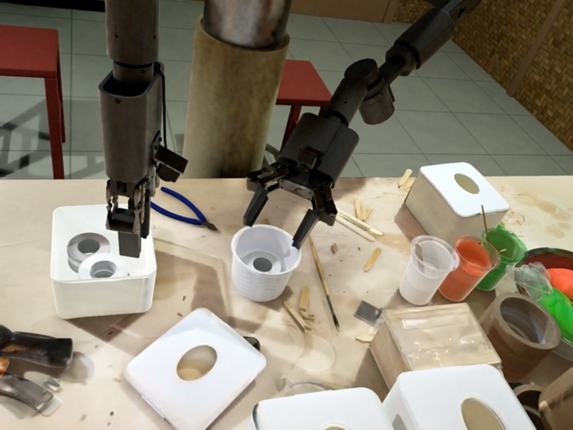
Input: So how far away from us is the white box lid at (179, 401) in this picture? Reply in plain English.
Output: Roughly 23.1 inches from the viewpoint.
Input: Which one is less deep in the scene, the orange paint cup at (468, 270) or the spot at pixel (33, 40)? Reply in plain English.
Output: The orange paint cup at (468, 270) is in front.
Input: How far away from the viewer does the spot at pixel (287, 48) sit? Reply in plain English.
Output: About 34.7 inches.
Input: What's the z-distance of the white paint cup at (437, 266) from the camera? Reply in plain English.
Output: 31.5 inches.
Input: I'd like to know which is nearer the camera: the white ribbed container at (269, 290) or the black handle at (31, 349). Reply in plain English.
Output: The black handle is closer to the camera.
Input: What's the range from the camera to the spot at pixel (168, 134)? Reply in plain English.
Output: The depth is 89.2 inches.
